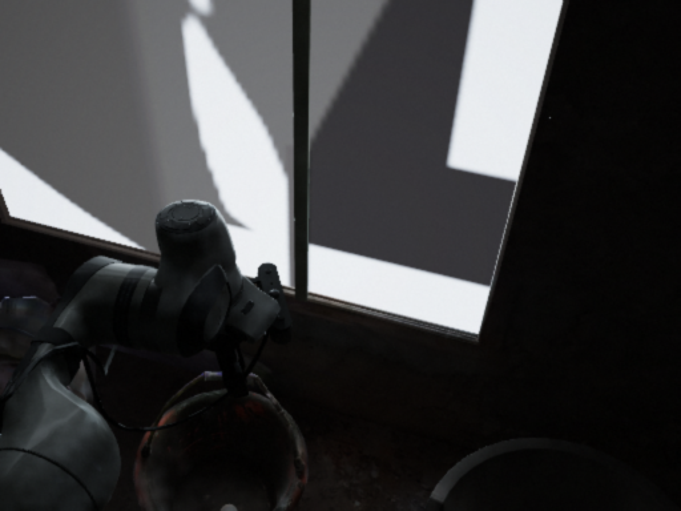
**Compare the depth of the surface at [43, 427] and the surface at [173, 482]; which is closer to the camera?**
surface at [43, 427]

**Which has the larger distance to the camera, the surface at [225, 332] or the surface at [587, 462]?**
surface at [587, 462]

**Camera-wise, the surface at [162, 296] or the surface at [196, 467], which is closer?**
surface at [162, 296]

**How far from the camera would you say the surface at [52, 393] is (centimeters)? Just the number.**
69.1

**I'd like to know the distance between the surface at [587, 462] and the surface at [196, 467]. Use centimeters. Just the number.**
72.5

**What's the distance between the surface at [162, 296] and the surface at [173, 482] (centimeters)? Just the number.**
69.2

